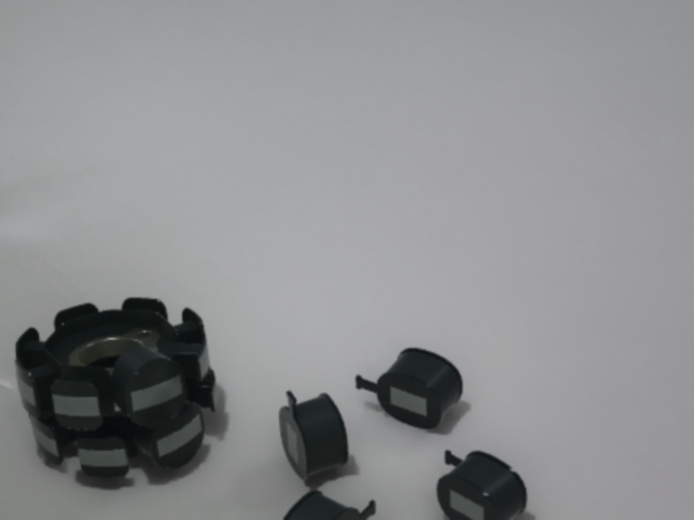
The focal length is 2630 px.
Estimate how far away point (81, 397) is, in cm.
112.2
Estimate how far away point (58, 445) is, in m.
1.16
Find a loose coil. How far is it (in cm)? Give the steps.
Position in the image: (415, 403)
Endpoints: (387, 412), (435, 353)
Span in the image = sqrt((435 - 387)^2 + (412 - 353)^2) = 76 px
Physical span: about 3.5 cm
Distance = focal length * physical span / span in the image = 2630 * 3.5 / 76 = 121.1 cm
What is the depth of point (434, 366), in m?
1.17
